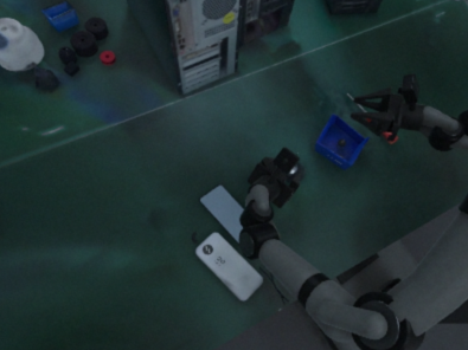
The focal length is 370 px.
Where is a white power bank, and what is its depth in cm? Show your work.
Position in the image: (239, 272)
Opposite edges: (203, 241), (254, 292)
Span in the image = √((254 − 203)² + (292 − 241)²) = 72 px
Physical span ≈ 16.2 cm
Depth = focal length × physical span / span in the image = 370 × 16.2 / 72 = 83.2 cm
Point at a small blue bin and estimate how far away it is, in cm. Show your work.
Position in the image: (66, 15)
Opposite edges: (48, 22), (74, 9)
Span in the image = √((74 − 48)² + (22 − 9)²) = 29 px
Physical span ≈ 7.9 cm
Depth = focal length × physical span / span in the image = 370 × 7.9 / 29 = 100.8 cm
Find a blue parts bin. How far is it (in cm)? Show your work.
Position in the image: (357, 143)
Opposite edges: (322, 130), (358, 154)
Span in the image = √((358 − 322)² + (154 − 130)²) = 43 px
Physical span ≈ 11.4 cm
Depth = focal length × physical span / span in the image = 370 × 11.4 / 43 = 98.1 cm
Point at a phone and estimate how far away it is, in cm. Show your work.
Position in the image: (226, 219)
Opposite edges: (218, 222), (238, 203)
Span in the image = √((238 − 218)² + (222 − 203)²) = 28 px
Physical span ≈ 6.7 cm
Depth = focal length × physical span / span in the image = 370 × 6.7 / 28 = 88.5 cm
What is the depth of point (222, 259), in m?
0.837
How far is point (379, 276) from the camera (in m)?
1.460
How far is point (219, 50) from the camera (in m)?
0.918
